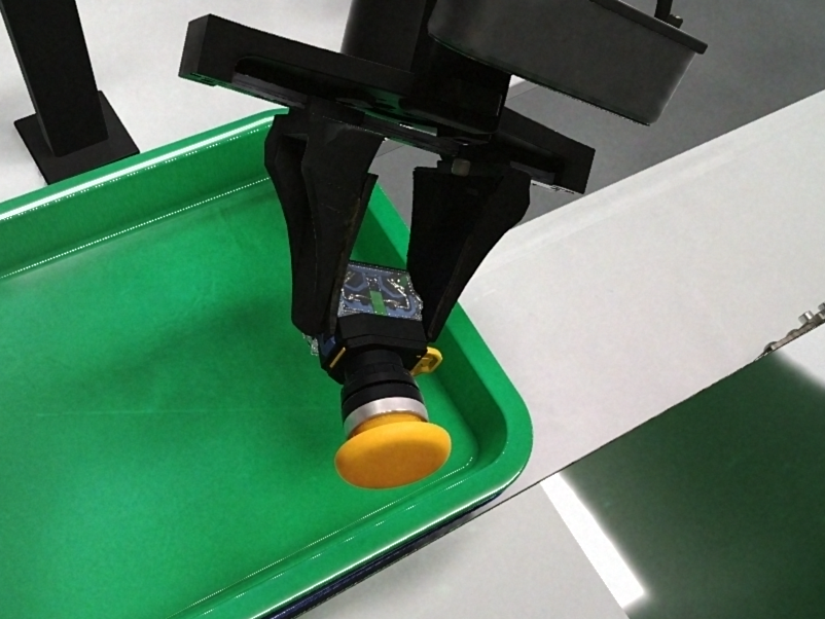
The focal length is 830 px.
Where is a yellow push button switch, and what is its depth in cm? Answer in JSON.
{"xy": [375, 332], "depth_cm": 27.9}
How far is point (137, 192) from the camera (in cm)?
45.8
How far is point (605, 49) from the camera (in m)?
0.225
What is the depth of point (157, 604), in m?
0.373
